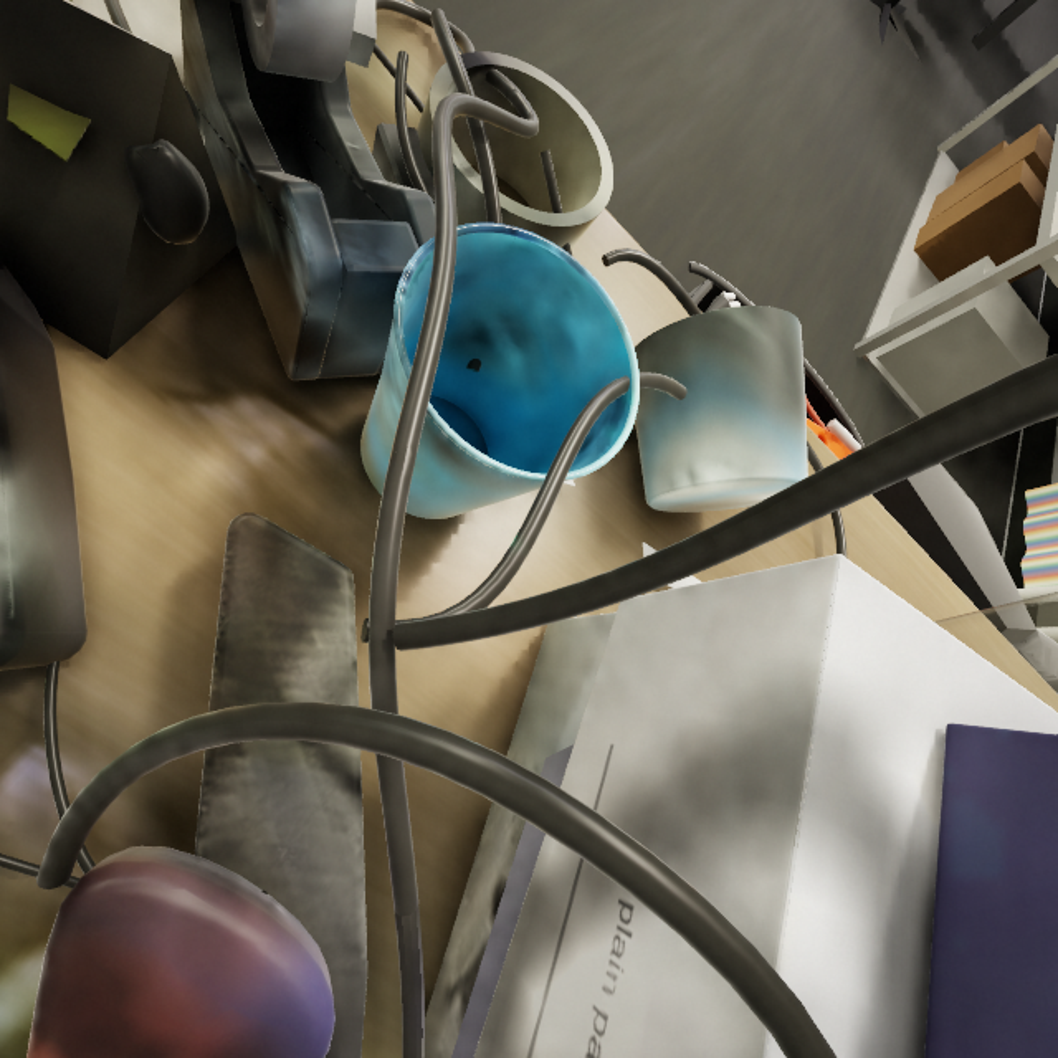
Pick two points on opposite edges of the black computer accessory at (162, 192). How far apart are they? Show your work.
Physical span ~ 2.0 cm
Edges: (138, 201), (202, 179)
Span in pixels = sqrt((202 - 138)**2 + (201 - 179)**2) = 68 px
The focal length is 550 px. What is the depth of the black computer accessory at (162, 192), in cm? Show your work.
Depth = focal length * physical span / span in pixels = 550 * 2.0 / 68 = 16.2 cm
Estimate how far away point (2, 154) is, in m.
0.152
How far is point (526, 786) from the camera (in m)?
0.070
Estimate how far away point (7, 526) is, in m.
0.138
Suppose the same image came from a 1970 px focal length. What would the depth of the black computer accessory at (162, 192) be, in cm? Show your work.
Depth = focal length * physical span / span in pixels = 1970 * 2.0 / 68 = 57.9 cm
